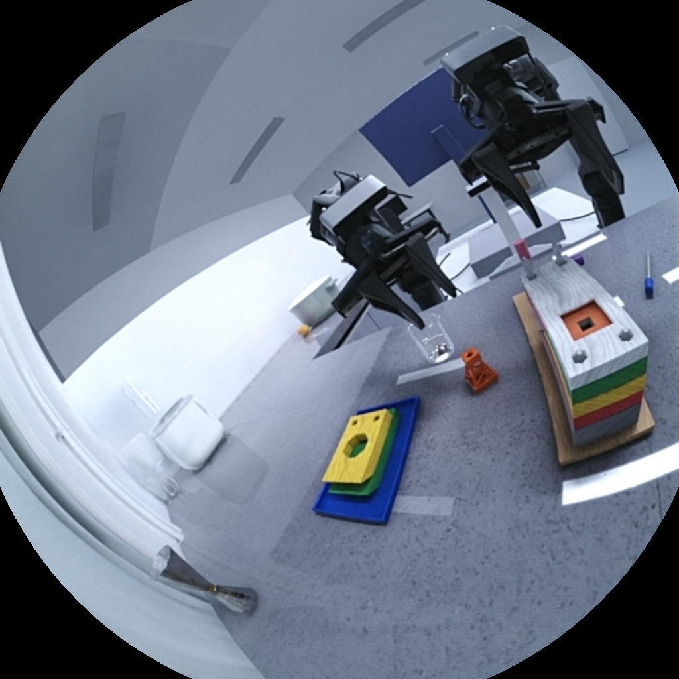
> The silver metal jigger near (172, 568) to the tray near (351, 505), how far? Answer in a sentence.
In the real scene, the silver metal jigger near (172, 568) and the tray near (351, 505) are separated by 19.9cm, point to point.
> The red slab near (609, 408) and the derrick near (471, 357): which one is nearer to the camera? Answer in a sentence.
Between the derrick near (471, 357) and the red slab near (609, 408), the nearer to the camera turns out to be the red slab.
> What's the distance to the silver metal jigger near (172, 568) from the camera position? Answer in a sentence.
Relative to the camera, the silver metal jigger near (172, 568) sits at a depth of 13.1cm.
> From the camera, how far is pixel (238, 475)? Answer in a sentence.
The distance between the lens and pixel (238, 475) is 45.6cm.
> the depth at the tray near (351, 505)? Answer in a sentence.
The tray near (351, 505) is at a depth of 22.9cm.
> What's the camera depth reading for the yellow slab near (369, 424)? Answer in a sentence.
In camera coordinates, the yellow slab near (369, 424) has a depth of 28.4cm.
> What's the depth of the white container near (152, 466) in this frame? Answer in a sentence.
Seen from the camera, the white container near (152, 466) lies at a depth of 59.1cm.
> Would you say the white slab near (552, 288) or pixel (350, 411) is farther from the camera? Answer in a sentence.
From the camera's viewpoint, the farther of the white slab near (552, 288) and pixel (350, 411) is pixel (350, 411).
